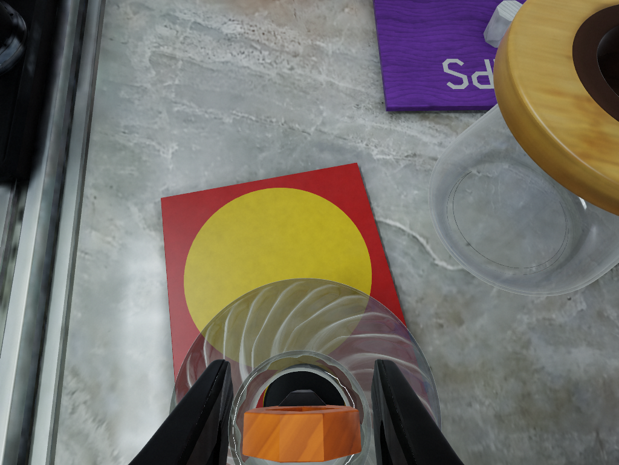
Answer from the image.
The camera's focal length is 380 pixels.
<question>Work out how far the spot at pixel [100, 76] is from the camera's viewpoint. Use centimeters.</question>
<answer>It's about 27.5 centimeters away.</answer>
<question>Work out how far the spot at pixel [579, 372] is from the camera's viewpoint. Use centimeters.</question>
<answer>It's about 20.3 centimeters away.</answer>
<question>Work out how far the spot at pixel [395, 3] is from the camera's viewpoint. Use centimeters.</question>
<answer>It's about 29.4 centimeters away.</answer>
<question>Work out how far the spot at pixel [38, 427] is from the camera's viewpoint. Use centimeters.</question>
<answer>It's about 20.3 centimeters away.</answer>
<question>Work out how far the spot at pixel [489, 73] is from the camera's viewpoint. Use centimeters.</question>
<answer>It's about 26.9 centimeters away.</answer>
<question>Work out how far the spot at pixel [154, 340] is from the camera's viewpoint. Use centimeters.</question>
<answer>It's about 20.6 centimeters away.</answer>
